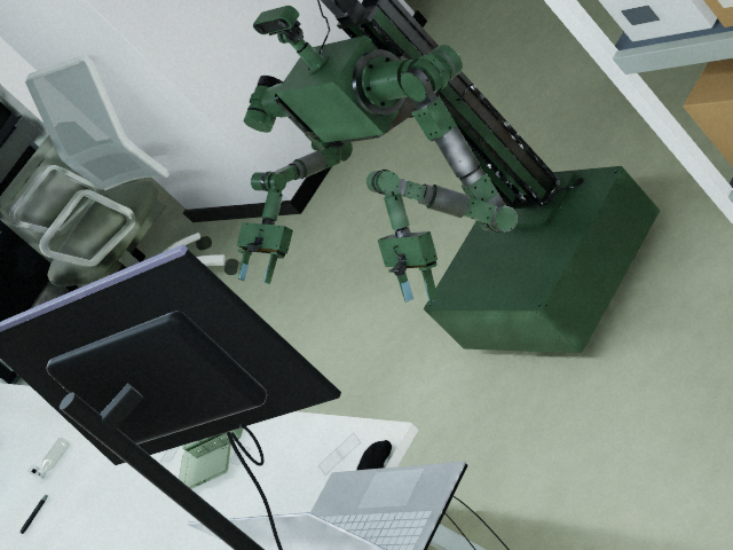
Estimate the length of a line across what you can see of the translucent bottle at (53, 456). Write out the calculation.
True size ≈ 10.2 cm
Edges: (43, 470), (65, 440)
Size in pixels = √((65 − 43)² + (470 − 440)²) = 37 px
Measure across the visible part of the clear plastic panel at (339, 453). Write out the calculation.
True size ≈ 10.6 cm
Edges: (321, 470), (357, 437)
Size in pixels = √((357 − 321)² + (470 − 437)²) = 49 px
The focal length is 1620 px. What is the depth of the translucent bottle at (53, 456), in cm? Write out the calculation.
Distance from the camera = focal length × true size / size in pixels = 1620 × 10.2 / 37 = 446.6 cm
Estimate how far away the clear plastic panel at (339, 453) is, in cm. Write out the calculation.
Distance from the camera = focal length × true size / size in pixels = 1620 × 10.6 / 49 = 350.4 cm
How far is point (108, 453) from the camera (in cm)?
298.2
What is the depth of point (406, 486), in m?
3.129
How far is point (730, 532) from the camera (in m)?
3.697
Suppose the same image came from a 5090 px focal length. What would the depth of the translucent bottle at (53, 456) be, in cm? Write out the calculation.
Distance from the camera = focal length × true size / size in pixels = 5090 × 10.2 / 37 = 1403.2 cm
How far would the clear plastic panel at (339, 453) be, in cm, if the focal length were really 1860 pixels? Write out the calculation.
Distance from the camera = focal length × true size / size in pixels = 1860 × 10.6 / 49 = 402.4 cm
